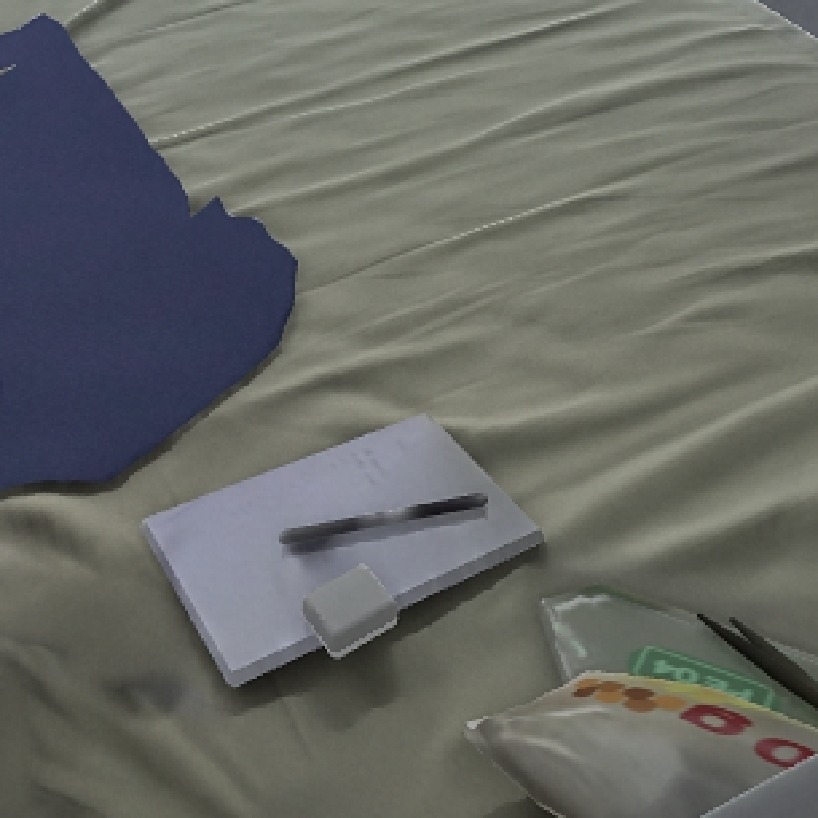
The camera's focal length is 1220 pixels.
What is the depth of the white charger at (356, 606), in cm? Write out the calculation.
Real size ~ 5.0 cm
Opposite edges: (314, 632), (386, 588)
Size in the image = sqrt((386 - 314)**2 + (632 - 588)**2) = 84 px
Distance from the camera = focal length * real size / size in the image = 1220 * 5.0 / 84 = 72.6 cm
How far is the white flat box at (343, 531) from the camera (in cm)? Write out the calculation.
Real size ~ 21.6 cm
Opposite edges: (183, 606), (480, 467)
Size in the image = sqrt((480 - 183)**2 + (606 - 467)**2) = 328 px
Distance from the camera = focal length * real size / size in the image = 1220 * 21.6 / 328 = 80.3 cm
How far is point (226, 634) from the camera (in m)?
0.741
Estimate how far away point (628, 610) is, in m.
0.740
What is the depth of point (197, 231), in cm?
103.6
